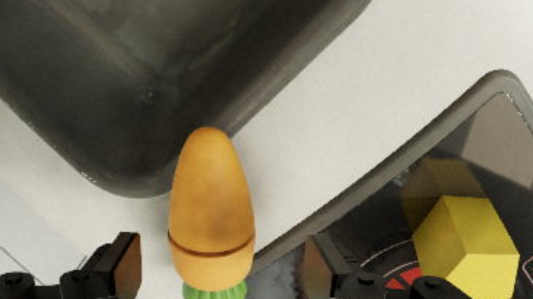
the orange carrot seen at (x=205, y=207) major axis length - 48 mm
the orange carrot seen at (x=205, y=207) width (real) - 31 mm
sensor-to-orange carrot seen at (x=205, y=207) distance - 149 mm
